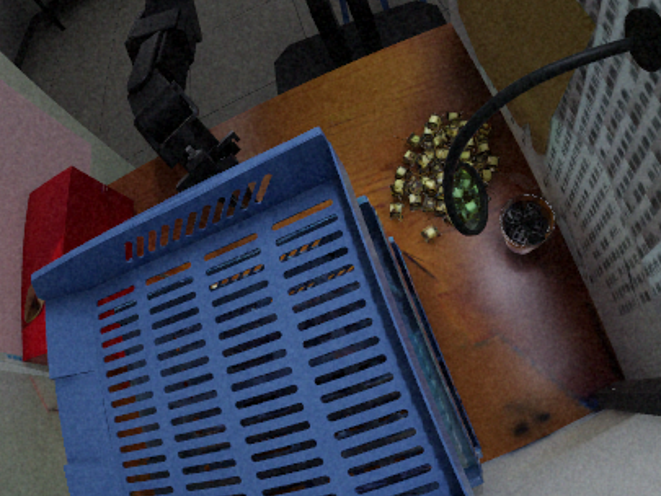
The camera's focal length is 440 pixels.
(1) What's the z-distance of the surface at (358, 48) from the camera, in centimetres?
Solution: 133.5 cm
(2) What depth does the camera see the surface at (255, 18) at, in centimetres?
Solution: 195.9 cm
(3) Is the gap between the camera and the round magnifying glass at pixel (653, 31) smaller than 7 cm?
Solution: No
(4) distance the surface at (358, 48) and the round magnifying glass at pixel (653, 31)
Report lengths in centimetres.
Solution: 130.3 cm
